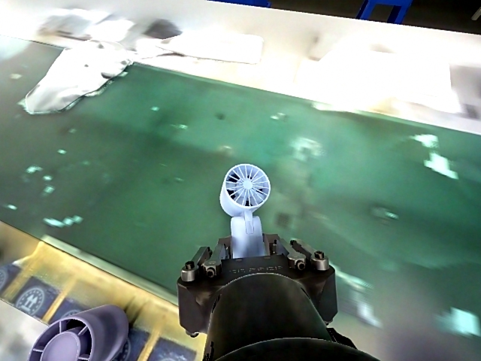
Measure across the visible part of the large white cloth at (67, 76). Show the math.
Physical size ~ 23.8 cm
Edges: (25, 99), (123, 46)
Size in the image = sqrt((123 - 25)**2 + (99 - 46)**2) = 111 px
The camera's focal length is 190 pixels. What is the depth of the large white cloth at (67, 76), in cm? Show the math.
Distance = focal length * physical size / size in the image = 190 * 23.8 / 111 = 40.7 cm
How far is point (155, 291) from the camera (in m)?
0.231
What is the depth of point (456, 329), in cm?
20.7
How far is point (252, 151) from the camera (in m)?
0.331
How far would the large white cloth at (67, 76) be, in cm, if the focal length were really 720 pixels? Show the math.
Distance = focal length * physical size / size in the image = 720 * 23.8 / 111 = 154.4 cm
